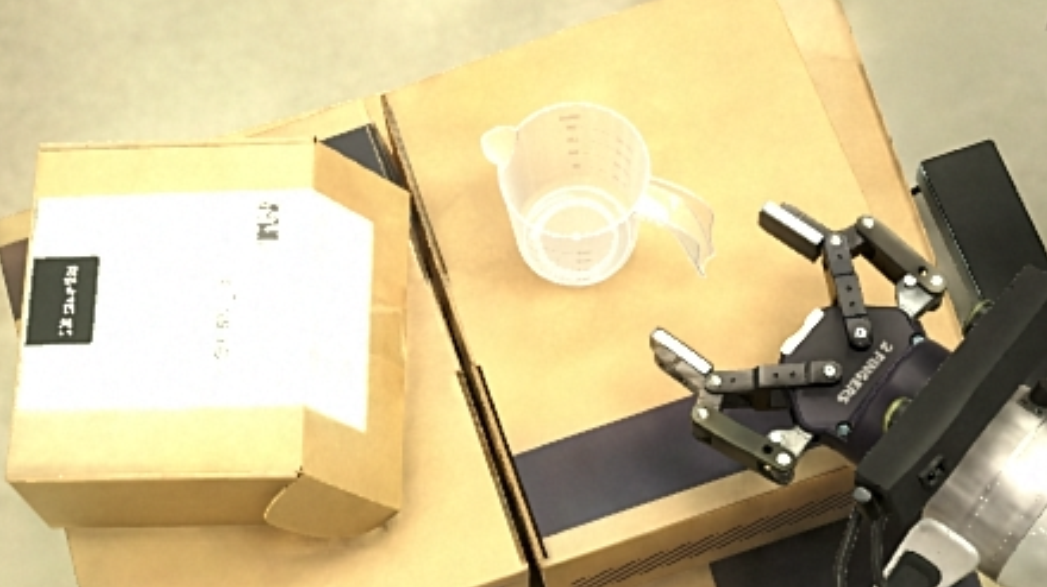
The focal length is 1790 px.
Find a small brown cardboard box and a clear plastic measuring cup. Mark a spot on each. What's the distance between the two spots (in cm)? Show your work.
Small brown cardboard box: at (289, 272), depth ≈ 96.1 cm
Clear plastic measuring cup: at (567, 162), depth ≈ 102.9 cm
Gap across the image ≈ 17.1 cm
Depth gap = 102.9 - 96.1 = 6.8 cm
Distance = √(gap across the image² + depth gap²) = √(17.1² + 6.8²) = 18.4 cm
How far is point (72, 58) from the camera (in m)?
1.988
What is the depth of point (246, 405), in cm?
94.1
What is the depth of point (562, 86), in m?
1.072
